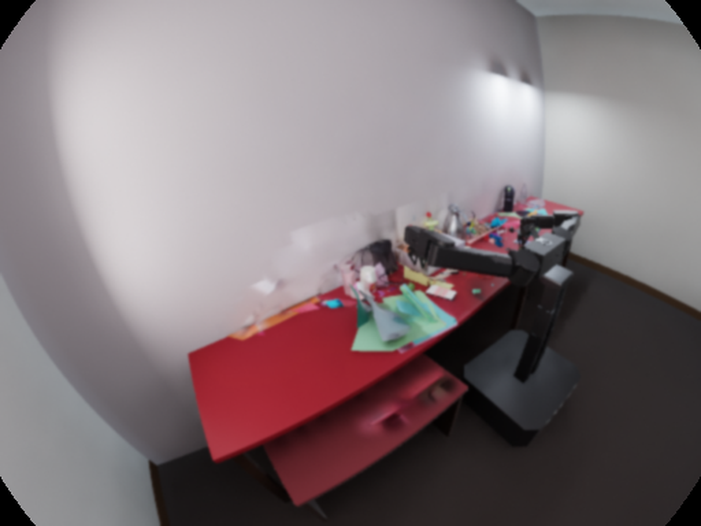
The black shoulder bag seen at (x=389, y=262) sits 1.57 m from the camera.
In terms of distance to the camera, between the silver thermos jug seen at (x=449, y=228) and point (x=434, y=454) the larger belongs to the silver thermos jug seen at (x=449, y=228).
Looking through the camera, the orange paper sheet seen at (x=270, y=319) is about 1.33 m away.
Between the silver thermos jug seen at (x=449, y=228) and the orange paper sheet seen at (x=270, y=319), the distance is 1.22 m.
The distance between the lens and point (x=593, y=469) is 0.85 m.
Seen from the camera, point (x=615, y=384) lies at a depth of 1.24 m.
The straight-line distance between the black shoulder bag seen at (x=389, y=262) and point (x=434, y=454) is 1.12 m.
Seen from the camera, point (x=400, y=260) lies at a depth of 1.66 m.
